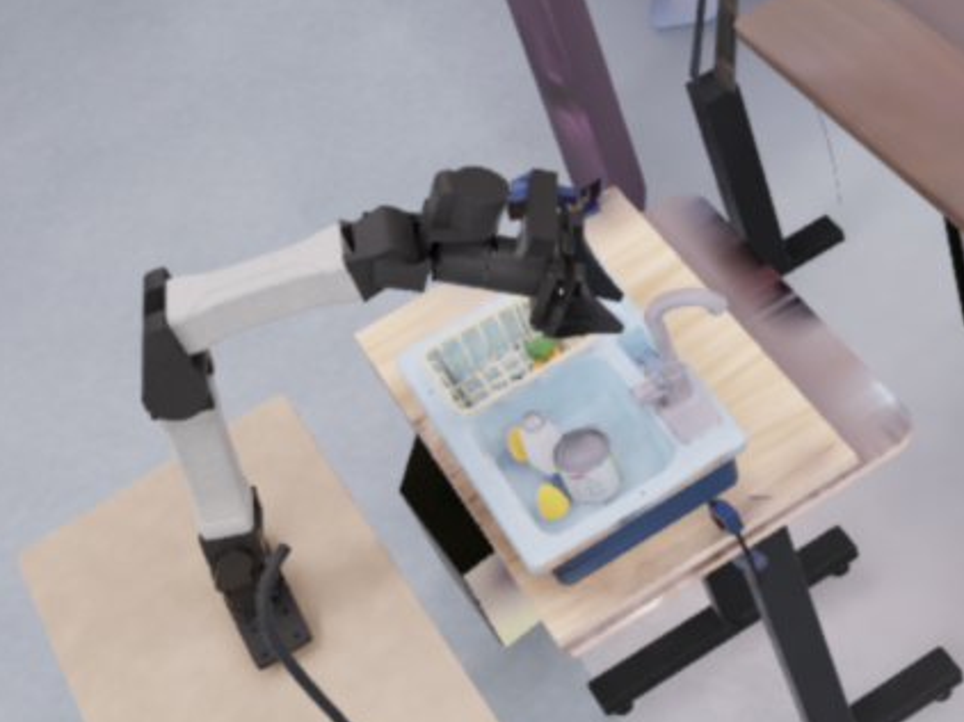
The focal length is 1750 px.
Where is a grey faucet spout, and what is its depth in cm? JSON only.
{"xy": [668, 350], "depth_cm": 184.6}
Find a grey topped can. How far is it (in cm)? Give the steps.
Position in the image: (585, 487)
Opposite edges: (571, 493), (621, 466)
Size in pixels = sqrt((621 - 571)^2 + (493 - 466)^2) = 57 px
True size ≈ 6.1 cm
Distance from the camera = focal length * true size / size in pixels = 1750 * 6.1 / 57 = 187.3 cm
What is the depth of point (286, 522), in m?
2.11
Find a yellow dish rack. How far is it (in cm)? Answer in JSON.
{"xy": [512, 387], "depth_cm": 197.5}
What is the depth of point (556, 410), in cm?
200.8
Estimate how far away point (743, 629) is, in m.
2.59
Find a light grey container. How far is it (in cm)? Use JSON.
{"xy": [540, 455], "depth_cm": 193.5}
